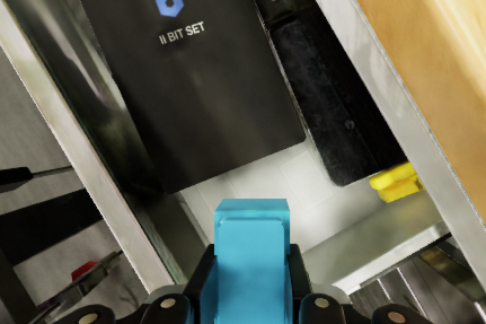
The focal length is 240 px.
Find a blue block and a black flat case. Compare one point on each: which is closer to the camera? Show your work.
Blue block: at (257, 316), depth ~ 9.6 cm
Black flat case: at (183, 31), depth ~ 19.0 cm
Compare the depths: 9.6 < 19.0
Closer to the camera: blue block
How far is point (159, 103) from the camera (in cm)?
19.4
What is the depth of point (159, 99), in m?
0.19
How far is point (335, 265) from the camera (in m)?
0.19
